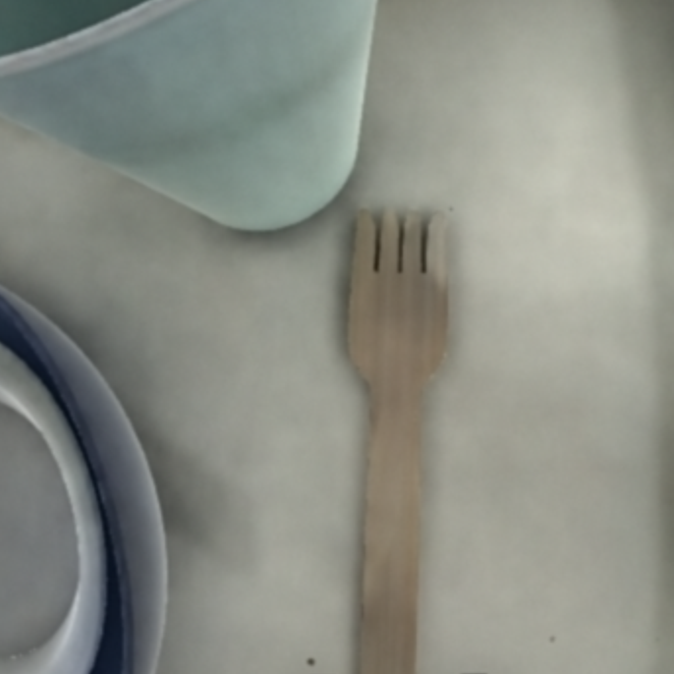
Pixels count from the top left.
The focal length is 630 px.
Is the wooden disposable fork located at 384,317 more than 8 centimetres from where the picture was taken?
Yes
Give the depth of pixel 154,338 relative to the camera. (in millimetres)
194 millimetres
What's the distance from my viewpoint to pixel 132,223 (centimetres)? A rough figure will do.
20 centimetres
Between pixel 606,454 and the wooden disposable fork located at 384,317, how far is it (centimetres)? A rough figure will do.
8 centimetres
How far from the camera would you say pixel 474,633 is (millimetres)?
170 millimetres
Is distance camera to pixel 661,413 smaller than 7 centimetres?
No
